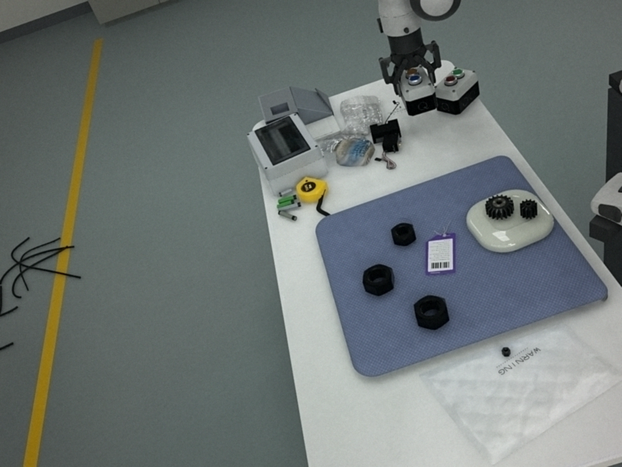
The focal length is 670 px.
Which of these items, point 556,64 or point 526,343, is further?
point 556,64

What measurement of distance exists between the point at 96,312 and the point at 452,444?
1.859m

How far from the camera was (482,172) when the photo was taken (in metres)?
1.411

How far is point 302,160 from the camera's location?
1.558 meters

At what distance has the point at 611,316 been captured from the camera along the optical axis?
1.111m

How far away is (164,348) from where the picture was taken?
7.654ft

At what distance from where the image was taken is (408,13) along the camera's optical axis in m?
1.428

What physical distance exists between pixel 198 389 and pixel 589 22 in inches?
94.34

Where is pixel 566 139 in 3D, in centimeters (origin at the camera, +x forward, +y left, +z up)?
(254.7, -97.4, 35.8)

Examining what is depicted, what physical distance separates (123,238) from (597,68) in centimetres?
213.1

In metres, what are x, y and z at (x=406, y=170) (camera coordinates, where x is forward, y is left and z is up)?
(1.530, -0.219, 0.143)

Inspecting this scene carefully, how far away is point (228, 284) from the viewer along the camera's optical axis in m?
2.477

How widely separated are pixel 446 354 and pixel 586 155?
159.8cm

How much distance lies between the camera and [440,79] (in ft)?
5.797

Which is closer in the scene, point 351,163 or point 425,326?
point 425,326

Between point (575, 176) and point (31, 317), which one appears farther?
point (31, 317)

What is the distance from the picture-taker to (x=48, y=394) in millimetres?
2325
